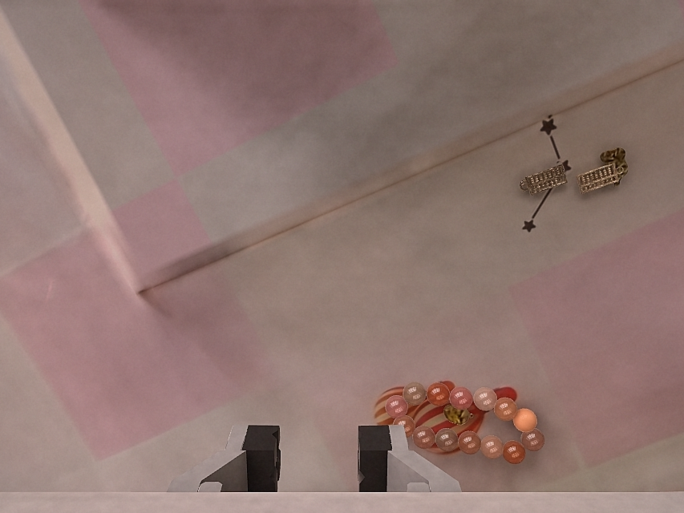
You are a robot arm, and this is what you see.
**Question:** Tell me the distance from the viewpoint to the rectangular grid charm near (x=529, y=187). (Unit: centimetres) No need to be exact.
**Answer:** 25 centimetres

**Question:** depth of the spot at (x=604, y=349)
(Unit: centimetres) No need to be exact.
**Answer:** 27 centimetres

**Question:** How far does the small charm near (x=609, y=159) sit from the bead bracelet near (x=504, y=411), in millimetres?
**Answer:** 116 millimetres

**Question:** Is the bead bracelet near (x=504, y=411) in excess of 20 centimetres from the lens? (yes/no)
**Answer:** yes

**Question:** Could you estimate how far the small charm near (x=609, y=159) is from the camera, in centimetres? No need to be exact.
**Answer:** 25 centimetres

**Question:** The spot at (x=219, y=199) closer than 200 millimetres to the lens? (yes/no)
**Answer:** no

